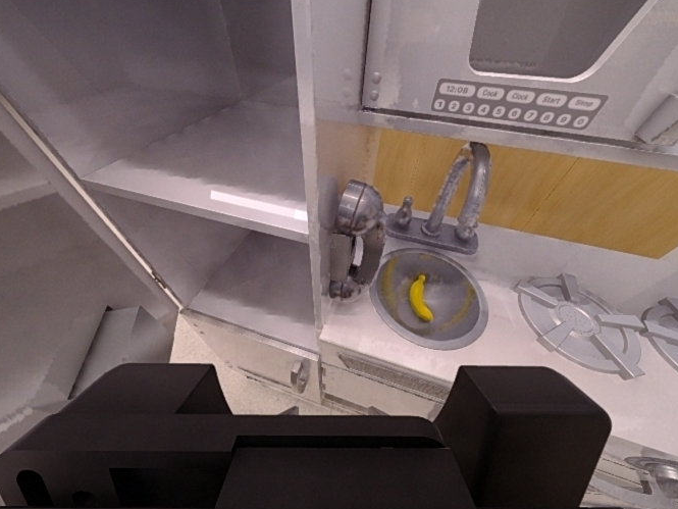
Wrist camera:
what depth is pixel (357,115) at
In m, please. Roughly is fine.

0.20

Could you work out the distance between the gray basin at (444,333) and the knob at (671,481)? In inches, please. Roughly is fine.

9

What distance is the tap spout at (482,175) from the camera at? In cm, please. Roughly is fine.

23

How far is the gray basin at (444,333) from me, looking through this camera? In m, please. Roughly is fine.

0.34

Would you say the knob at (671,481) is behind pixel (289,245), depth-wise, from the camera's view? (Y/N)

N

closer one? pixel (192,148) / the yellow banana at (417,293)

pixel (192,148)

